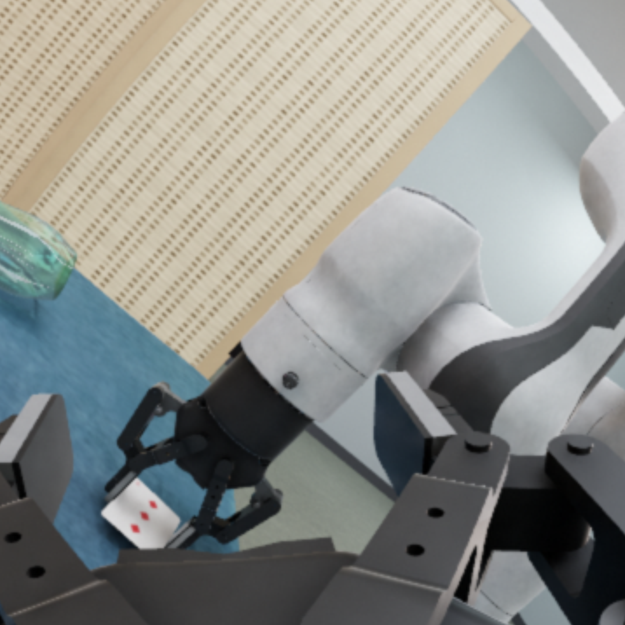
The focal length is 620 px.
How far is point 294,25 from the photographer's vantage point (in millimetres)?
1251

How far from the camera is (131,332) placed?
33.84 inches

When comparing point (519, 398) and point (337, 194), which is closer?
point (519, 398)

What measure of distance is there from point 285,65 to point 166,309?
0.598 m

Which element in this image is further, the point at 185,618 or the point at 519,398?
the point at 519,398

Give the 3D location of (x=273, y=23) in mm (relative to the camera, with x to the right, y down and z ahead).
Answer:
(-71, -622, 1246)

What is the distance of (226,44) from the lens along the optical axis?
1.245 metres

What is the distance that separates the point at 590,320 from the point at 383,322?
5.52 inches

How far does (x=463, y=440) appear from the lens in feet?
0.365

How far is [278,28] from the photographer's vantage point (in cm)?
124.9

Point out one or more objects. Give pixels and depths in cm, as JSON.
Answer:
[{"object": "green bottle", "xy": [32, 245], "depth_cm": 58.2}]

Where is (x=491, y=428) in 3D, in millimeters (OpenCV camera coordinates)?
(110, 71, 369)

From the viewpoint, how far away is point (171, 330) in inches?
53.84

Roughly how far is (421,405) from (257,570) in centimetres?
6.0

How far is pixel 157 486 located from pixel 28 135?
946mm

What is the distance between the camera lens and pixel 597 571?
0.284 feet

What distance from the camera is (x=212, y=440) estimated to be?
0.456m

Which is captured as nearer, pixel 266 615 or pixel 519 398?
pixel 266 615
